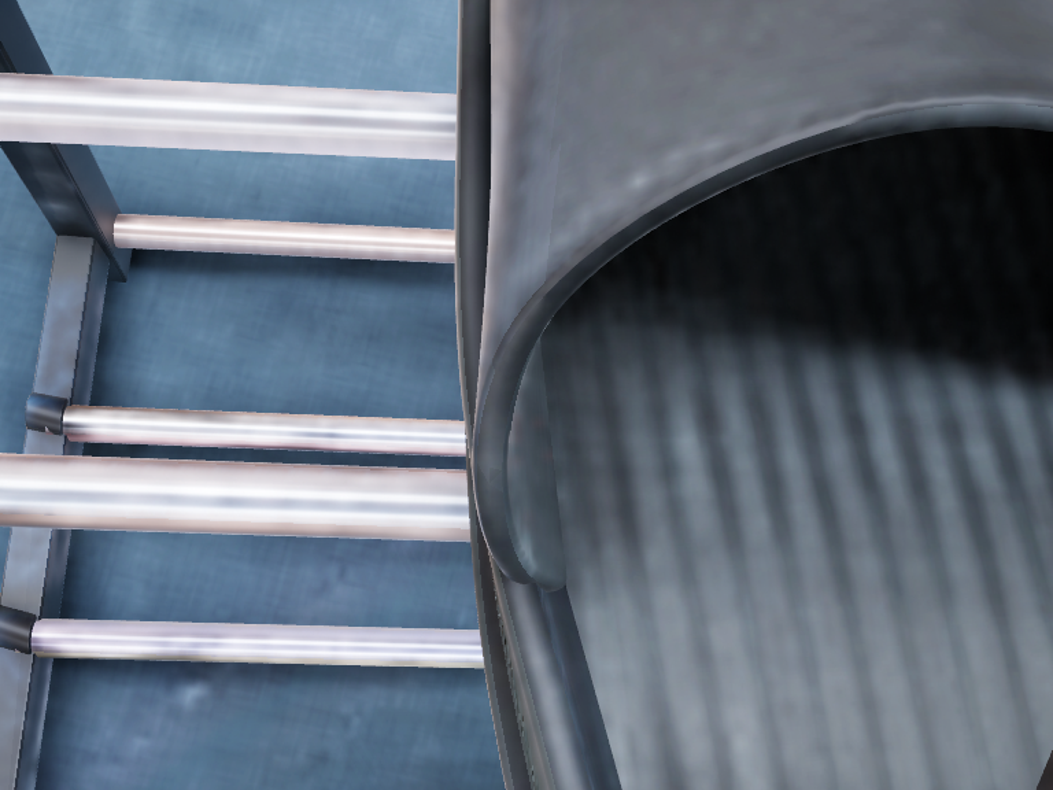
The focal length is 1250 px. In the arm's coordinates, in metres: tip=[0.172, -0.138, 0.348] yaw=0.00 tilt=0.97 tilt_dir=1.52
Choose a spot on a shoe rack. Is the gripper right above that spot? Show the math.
Shoe rack: pixel (89, 231)
Going straight down, the gripper lands at: (453, 767)
Offset right in the image ≈ -0.104 m
Offset up in the image ≈ 0.142 m
Image right, in the arm's axes = (cos(yaw), sin(yaw)) = (cos(0.00), sin(0.00)) = (1.000, 0.000)
Image up, in the arm's axes = (-sin(yaw), cos(yaw)) = (0.000, 1.000)
Move = offset right * image right + offset up * image up = -0.104 * (1.000, 0.000) + 0.142 * (0.000, 1.000) = (-0.104, 0.142) m
New position = tip + move = (0.172, -0.138) + (-0.104, 0.142) = (0.068, 0.004) m
Distance to move = sqrt((-0.104)^2 + 0.142^2) = 0.176 m
Lined up (within 0.02 m)? 0.176 >= 0.02, so no
